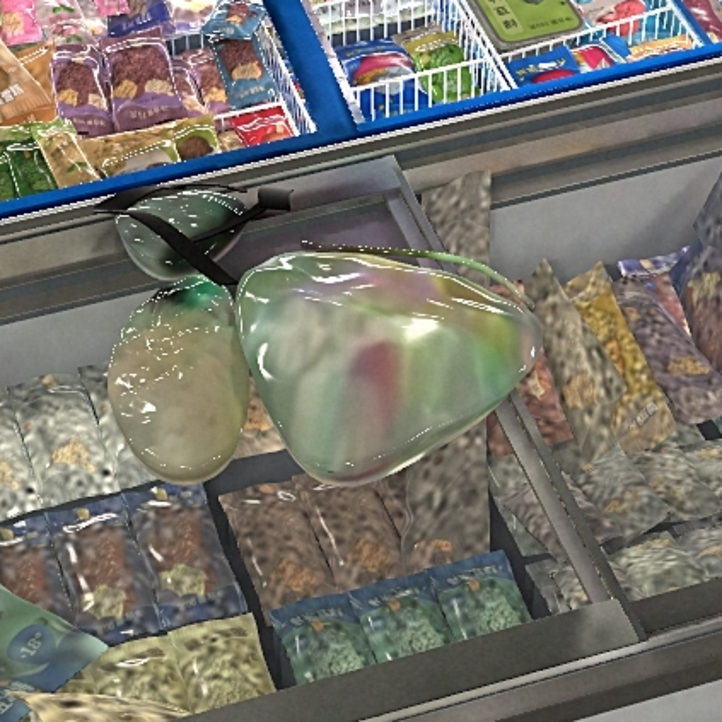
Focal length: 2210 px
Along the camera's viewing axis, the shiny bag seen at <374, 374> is 220 cm out.
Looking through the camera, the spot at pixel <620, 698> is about 203 cm away.
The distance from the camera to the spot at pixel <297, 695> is 201 cm.
